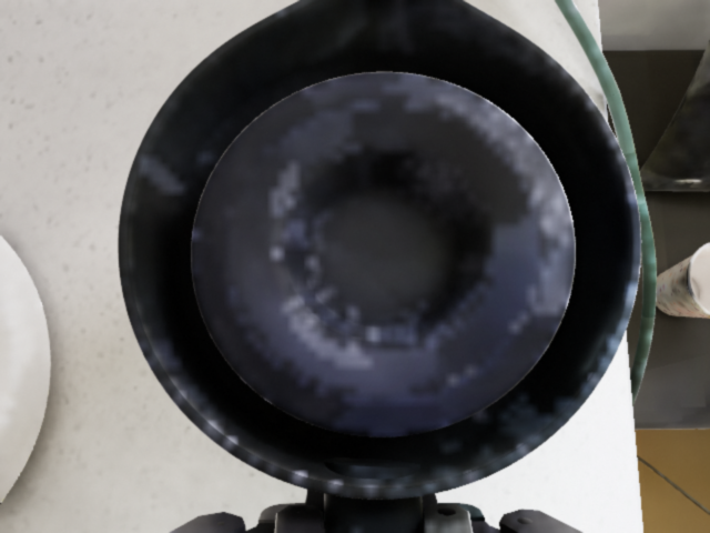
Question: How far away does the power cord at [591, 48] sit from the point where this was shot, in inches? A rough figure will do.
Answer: 13 inches.

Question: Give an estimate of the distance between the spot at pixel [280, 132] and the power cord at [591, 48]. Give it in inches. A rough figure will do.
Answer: It comes to 10 inches.

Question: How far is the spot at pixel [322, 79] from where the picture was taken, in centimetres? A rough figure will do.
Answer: Around 19 centimetres.

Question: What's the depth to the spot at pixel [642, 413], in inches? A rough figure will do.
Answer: That's 29 inches.

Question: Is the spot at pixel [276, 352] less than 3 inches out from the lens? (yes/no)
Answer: No.

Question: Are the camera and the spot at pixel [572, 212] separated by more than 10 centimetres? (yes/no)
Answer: Yes.

